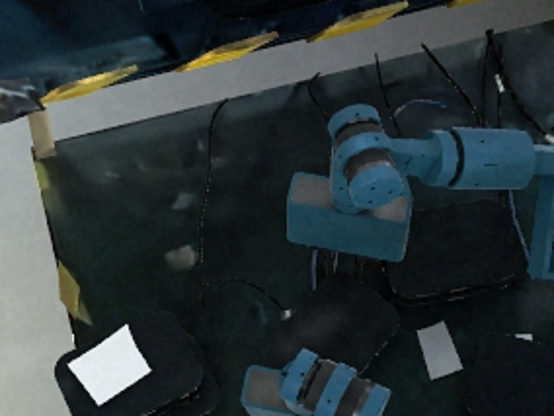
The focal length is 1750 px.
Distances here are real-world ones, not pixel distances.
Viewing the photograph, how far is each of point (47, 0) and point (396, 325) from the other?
1.989 ft

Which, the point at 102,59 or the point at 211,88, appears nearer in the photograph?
the point at 102,59

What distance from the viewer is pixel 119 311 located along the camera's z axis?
2208mm

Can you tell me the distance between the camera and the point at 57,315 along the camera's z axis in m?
3.032

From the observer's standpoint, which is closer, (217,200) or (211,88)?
(217,200)

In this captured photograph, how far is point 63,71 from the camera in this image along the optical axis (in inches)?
86.24

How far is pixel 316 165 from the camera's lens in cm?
228.2

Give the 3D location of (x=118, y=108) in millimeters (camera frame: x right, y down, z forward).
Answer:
(-290, -181, 3191)

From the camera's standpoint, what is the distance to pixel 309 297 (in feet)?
7.021

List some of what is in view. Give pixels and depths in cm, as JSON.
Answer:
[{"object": "white paper slip", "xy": [125, 362], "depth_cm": 208.7}, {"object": "black box", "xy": [441, 262], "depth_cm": 215.8}, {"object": "small paper slip", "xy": [443, 352], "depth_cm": 217.1}]

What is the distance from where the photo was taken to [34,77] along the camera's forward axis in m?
2.188

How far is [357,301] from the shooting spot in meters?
2.136

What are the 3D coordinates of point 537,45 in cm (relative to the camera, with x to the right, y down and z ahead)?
(34.8, -21.6, 234.3)

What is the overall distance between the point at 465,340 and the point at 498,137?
344 mm

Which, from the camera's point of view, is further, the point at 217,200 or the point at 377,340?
the point at 217,200

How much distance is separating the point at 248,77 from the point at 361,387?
1.507 m

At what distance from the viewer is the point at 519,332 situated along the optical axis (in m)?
2.180

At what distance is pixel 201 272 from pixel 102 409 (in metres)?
0.248
